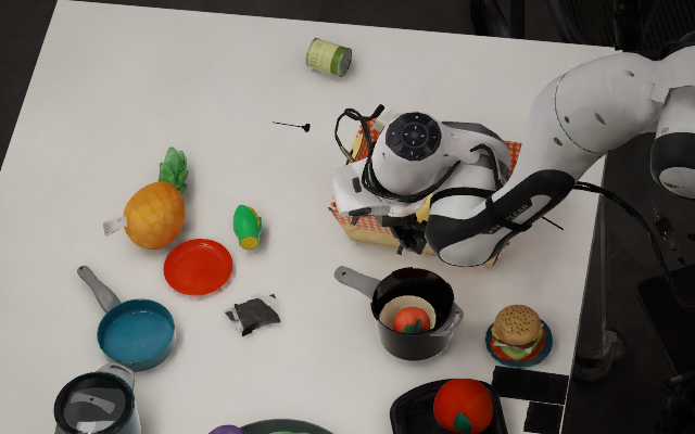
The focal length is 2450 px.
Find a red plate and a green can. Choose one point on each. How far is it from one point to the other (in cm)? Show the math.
Red plate: pixel (193, 276), depth ~ 360.1 cm
Green can: pixel (317, 60), depth ~ 378.7 cm
Difference across the image ~ 37.5 cm
Depth difference = 378.7 - 360.1 = 18.6 cm
Straight-line distance = sqrt(difference across the image**2 + depth difference**2) = sqrt(37.5**2 + 18.6**2) = 41.9 cm
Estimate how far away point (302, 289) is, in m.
3.57
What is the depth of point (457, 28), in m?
4.86
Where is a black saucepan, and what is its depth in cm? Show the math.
Location: (430, 291)
Edge pixels: (374, 320), (438, 275)
Apparent size = sqrt((438 - 374)**2 + (320 - 275)**2) = 78 px
Actual size ~ 11.6 cm
Distance = focal length * actual size / apparent size = 2450 * 11.6 / 78 = 364.4 cm
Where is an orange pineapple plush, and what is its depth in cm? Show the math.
Location: (154, 216)
Edge pixels: (139, 189), (182, 227)
Apparent size = sqrt((182 - 139)**2 + (227 - 189)**2) = 57 px
Actual size ~ 8.4 cm
Distance = focal length * actual size / apparent size = 2450 * 8.4 / 57 = 361.1 cm
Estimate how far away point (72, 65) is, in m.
3.87
